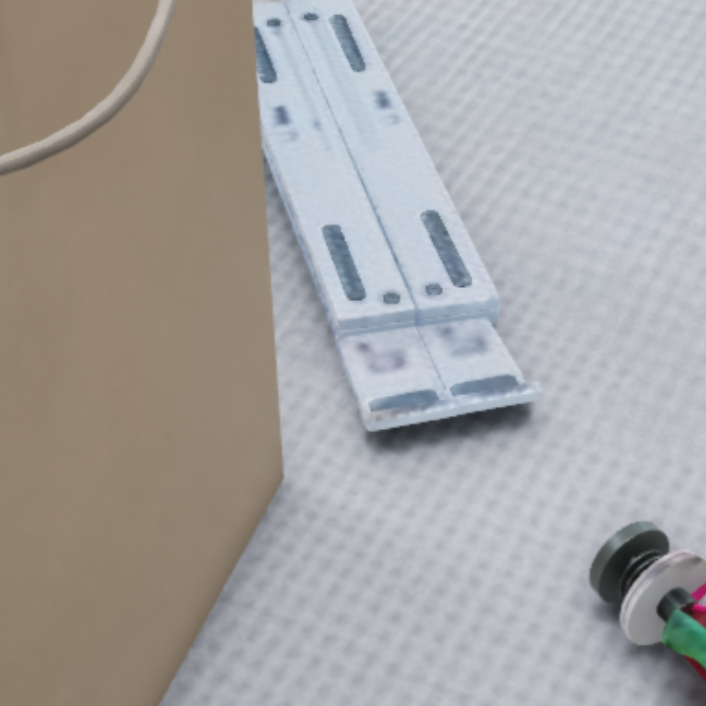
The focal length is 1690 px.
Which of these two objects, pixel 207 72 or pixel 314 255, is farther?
pixel 314 255

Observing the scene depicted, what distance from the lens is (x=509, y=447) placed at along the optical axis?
582 mm

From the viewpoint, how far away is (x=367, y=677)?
514 mm

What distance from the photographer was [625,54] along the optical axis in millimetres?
756

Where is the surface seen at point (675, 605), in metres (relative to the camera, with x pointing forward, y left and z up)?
(0.503, -0.095, -0.074)

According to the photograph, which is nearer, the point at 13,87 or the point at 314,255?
the point at 13,87

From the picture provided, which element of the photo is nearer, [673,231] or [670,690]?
[670,690]

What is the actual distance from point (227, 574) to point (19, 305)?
0.612 feet

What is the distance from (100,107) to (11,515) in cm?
17.8

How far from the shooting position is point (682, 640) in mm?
489

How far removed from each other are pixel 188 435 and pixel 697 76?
36.2 centimetres

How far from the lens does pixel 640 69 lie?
748mm

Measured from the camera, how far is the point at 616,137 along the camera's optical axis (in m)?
0.711

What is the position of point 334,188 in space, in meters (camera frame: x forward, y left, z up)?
(0.664, 0.007, 0.065)

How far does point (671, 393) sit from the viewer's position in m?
0.600

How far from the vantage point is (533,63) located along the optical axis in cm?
75.2

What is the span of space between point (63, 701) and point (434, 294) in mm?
235

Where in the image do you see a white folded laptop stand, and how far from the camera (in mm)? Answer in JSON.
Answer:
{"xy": [330, 174], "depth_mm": 671}
